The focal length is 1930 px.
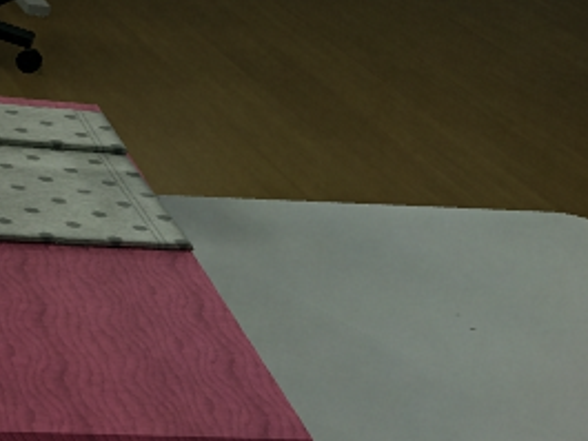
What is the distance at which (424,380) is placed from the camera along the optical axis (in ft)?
3.635

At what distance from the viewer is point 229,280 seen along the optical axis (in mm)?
1206

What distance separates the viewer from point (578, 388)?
1.135 meters

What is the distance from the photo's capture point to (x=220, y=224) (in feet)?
4.278

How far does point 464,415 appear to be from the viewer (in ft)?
3.508

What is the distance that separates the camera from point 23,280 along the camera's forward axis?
934mm

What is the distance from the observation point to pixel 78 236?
3.258 ft

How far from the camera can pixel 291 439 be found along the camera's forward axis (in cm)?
81.6

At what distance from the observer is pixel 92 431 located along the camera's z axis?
2.594 feet
